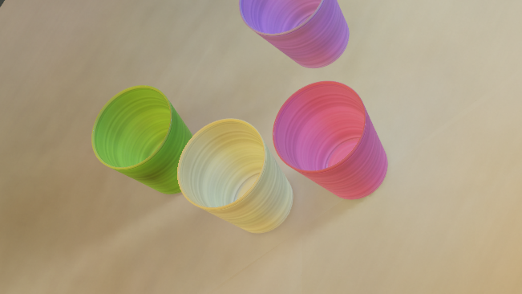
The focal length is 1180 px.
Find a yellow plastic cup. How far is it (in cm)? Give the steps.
Pixel: (208, 172)
Edges: (185, 145), (292, 199)
Size in the image = sqrt((292 - 185)^2 + (199 - 145)^2) = 120 px
Physical size ≈ 9.9 cm
Depth = focal length * physical size / size in the image = 1180 * 9.9 / 120 = 97.3 cm
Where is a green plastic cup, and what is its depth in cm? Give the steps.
Pixel: (143, 150)
Edges: (128, 175), (166, 97)
Size in the image = sqrt((166 - 128)^2 + (175 - 97)^2) = 87 px
Physical size ≈ 7.3 cm
Depth = focal length * physical size / size in the image = 1180 * 7.3 / 87 = 99.0 cm
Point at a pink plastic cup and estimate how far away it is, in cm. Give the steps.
Pixel: (331, 139)
Edges: (283, 104), (387, 168)
Size in the image = sqrt((387 - 283)^2 + (168 - 104)^2) = 122 px
Physical size ≈ 9.8 cm
Depth = focal length * physical size / size in the image = 1180 * 9.8 / 122 = 94.8 cm
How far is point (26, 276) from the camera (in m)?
1.06
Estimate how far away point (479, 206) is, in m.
0.90
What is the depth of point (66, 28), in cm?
119.7
